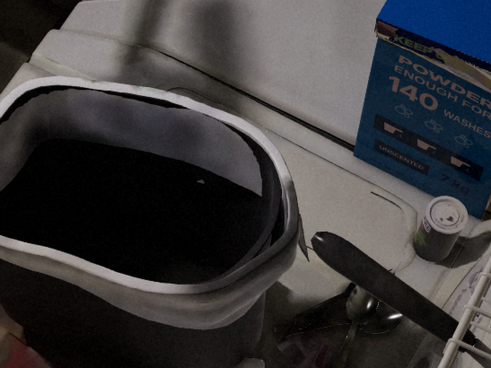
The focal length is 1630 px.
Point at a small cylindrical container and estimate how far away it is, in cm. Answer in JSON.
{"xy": [432, 242], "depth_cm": 171.5}
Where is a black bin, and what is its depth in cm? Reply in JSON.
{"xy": [129, 237], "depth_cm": 167.4}
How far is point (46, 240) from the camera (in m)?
1.651
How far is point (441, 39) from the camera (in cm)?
155.9
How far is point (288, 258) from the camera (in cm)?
141.7
